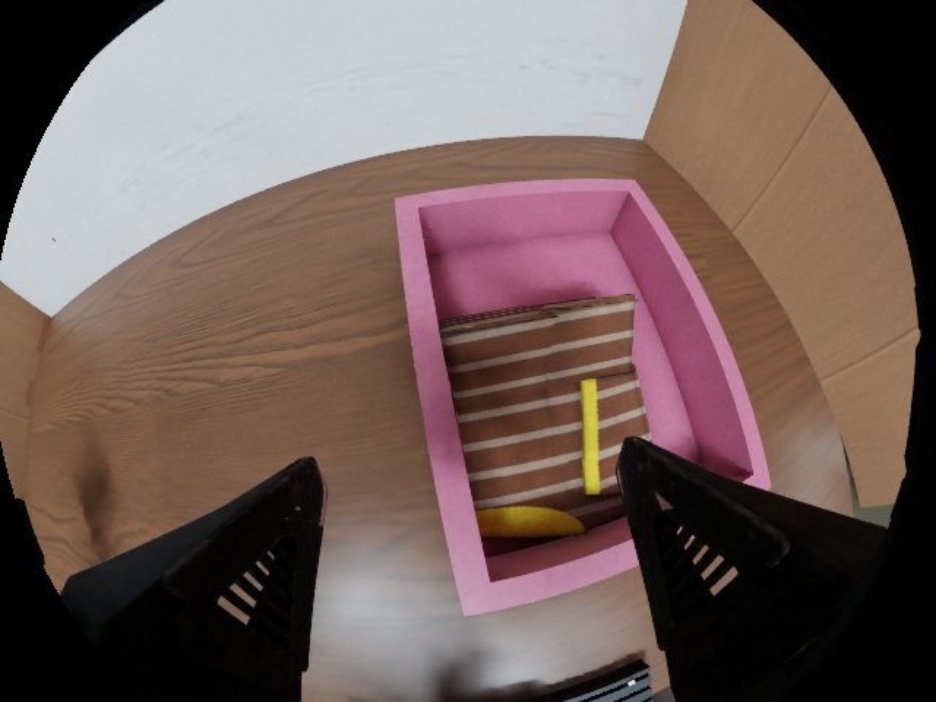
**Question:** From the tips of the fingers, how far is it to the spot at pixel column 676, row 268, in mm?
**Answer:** My estimate: 301 millimetres.

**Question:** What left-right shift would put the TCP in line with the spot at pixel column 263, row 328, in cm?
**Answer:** Estimate: 23.5 centimetres left.

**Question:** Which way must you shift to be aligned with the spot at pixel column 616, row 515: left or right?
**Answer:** Confirmed: right.

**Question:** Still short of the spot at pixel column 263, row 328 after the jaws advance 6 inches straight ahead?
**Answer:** yes

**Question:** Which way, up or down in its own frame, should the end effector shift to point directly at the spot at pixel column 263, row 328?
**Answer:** Move the gripper down.

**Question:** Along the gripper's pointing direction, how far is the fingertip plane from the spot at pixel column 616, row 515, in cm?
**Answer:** 9.0 centimetres ahead.

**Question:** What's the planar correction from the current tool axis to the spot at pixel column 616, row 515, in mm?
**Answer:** It's 135 millimetres right and 171 millimetres down.

